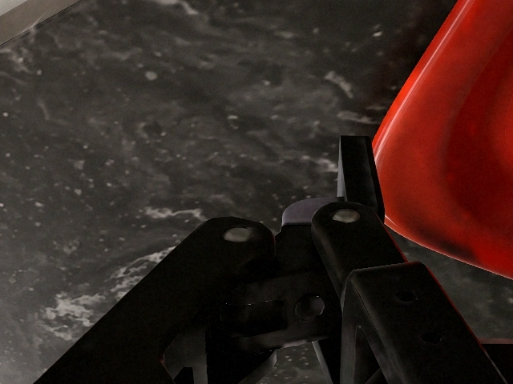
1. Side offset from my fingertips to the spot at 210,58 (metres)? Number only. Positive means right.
-0.064
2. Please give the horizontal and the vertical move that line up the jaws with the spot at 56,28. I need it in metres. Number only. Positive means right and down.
(-0.108, -0.020)
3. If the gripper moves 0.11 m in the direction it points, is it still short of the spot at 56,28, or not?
no
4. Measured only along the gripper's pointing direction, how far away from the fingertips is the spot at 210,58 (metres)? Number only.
0.061
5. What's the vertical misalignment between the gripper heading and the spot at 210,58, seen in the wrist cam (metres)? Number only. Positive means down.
-0.009
